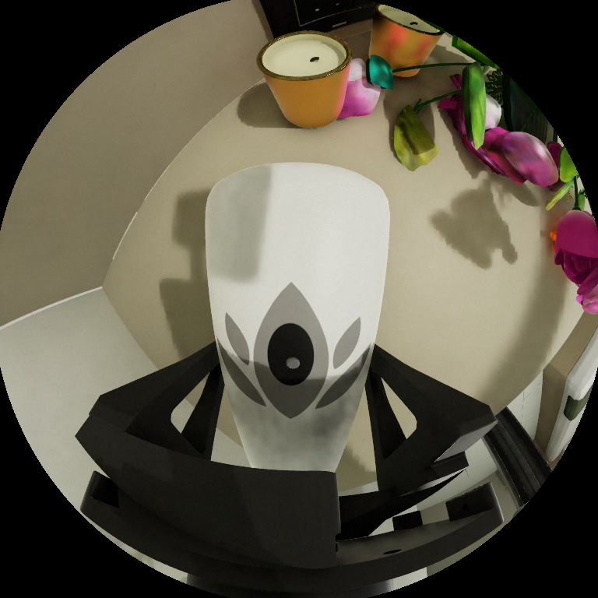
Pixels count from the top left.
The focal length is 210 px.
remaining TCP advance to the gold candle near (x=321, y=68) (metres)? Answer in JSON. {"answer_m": 0.031}
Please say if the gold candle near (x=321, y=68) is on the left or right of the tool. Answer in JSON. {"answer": "right"}
